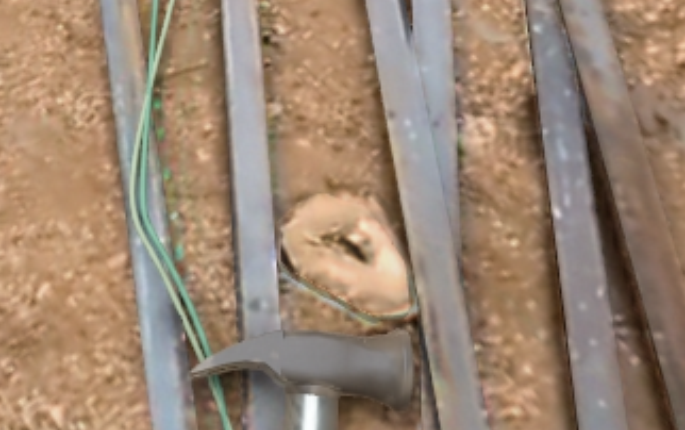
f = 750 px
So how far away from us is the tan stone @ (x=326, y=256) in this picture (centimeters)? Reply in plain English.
From where the picture was taken, the tan stone @ (x=326, y=256) is about 33.0 cm away.
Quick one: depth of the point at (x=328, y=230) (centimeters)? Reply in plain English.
The image puts the point at (x=328, y=230) at a depth of 33.3 cm.
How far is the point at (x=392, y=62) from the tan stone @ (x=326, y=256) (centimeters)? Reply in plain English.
The distance from the point at (x=392, y=62) to the tan stone @ (x=326, y=256) is 9.8 cm.
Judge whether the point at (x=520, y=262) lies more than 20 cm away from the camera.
yes
